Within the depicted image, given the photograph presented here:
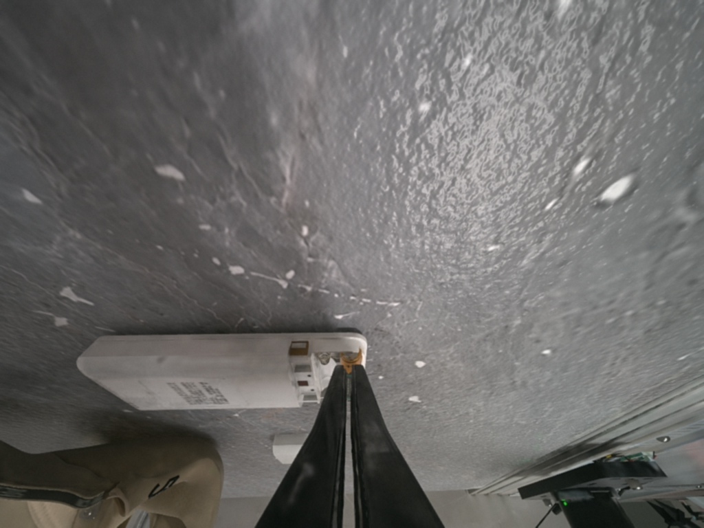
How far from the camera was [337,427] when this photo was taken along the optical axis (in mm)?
62

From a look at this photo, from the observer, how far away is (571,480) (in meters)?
0.265

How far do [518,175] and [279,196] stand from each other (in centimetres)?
7.2

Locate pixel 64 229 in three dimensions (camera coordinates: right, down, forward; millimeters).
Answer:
(-96, -11, 73)

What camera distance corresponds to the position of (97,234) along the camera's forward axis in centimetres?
7.4

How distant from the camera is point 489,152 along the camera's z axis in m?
0.061

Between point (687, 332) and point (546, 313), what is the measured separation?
8.8cm

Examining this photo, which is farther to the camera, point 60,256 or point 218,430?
point 218,430

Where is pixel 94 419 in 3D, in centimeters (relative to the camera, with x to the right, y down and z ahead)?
(-20.6, 12.4, 17.4)

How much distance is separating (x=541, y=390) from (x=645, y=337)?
0.223ft

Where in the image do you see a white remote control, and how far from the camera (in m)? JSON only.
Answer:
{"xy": [276, 378], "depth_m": 0.099}

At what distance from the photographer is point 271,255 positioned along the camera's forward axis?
0.266 feet

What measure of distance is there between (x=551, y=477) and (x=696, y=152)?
428 mm

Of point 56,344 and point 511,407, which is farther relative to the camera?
point 511,407

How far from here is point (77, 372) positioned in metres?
0.130

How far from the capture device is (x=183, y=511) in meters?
0.174

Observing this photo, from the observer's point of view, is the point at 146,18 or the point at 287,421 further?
the point at 287,421

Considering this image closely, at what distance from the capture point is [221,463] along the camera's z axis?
0.676 ft
